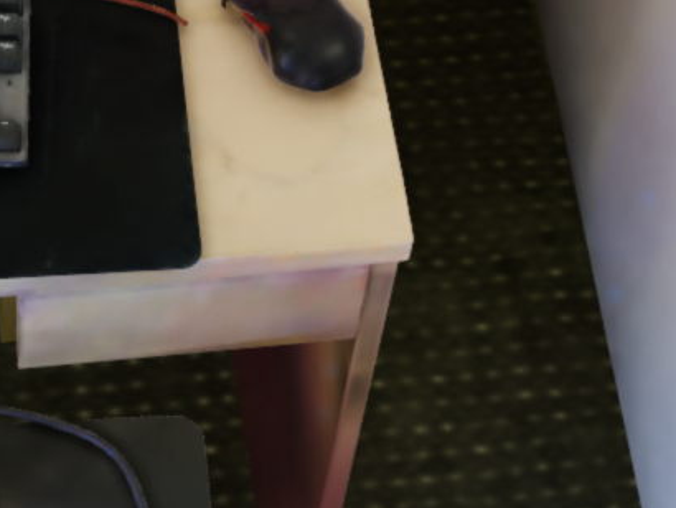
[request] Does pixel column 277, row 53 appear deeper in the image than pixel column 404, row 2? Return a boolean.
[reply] false
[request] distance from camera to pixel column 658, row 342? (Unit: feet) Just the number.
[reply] 8.6
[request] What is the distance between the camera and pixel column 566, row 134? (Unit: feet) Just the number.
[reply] 9.5
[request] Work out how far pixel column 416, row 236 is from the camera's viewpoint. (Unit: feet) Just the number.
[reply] 9.3
